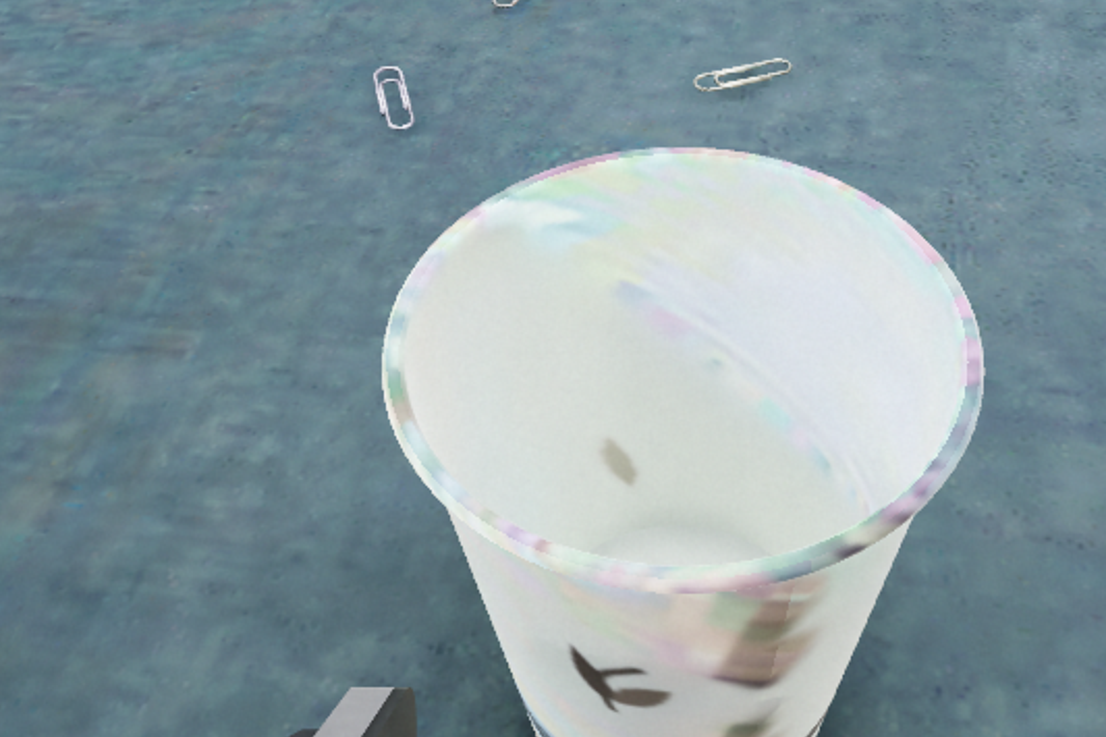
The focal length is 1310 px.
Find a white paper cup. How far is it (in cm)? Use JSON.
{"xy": [772, 426], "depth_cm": 22.5}
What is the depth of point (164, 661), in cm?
23.1
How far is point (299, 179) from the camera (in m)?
0.328
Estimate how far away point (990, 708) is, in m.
0.228
